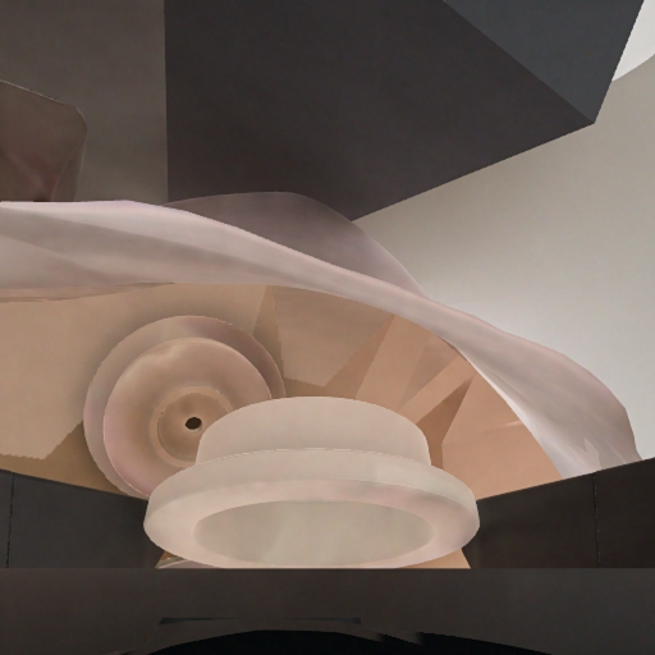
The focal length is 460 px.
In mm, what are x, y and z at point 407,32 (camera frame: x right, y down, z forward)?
(24, -90, 140)

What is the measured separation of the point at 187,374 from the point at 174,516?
0.071 metres

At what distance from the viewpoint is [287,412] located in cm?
9.1

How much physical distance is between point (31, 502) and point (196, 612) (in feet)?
0.215

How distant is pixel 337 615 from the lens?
16mm

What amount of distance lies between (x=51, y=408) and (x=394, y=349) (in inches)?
5.41

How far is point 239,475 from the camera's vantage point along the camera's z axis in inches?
2.98

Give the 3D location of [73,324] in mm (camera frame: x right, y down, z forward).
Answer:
(-90, -1, 163)

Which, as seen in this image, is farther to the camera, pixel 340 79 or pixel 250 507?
pixel 340 79

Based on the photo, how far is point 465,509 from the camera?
86 millimetres

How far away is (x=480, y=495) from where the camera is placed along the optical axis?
0.753ft

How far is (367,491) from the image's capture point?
7.8 cm

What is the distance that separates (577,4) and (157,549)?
0.191 meters

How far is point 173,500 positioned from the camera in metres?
0.081

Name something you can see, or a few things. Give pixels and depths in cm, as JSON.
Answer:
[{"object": "cream flanged cap", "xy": [296, 477], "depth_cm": 7.4}]

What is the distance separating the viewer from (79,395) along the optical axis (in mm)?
167

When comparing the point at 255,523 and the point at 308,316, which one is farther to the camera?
the point at 308,316

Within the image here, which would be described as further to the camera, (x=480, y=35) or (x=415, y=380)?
(x=415, y=380)
